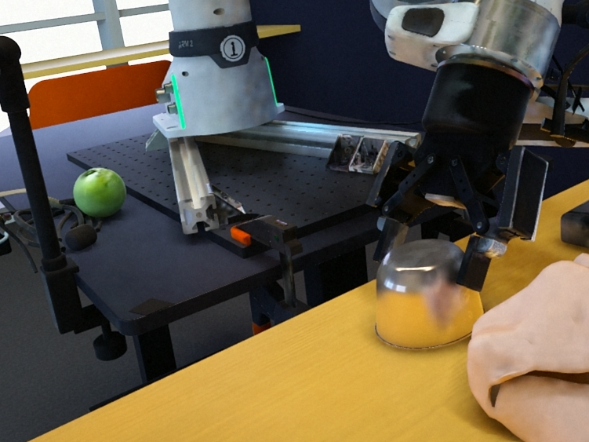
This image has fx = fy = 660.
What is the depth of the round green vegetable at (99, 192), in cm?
82.5
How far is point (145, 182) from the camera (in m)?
0.93
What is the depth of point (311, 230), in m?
0.72
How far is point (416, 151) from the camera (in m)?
0.55
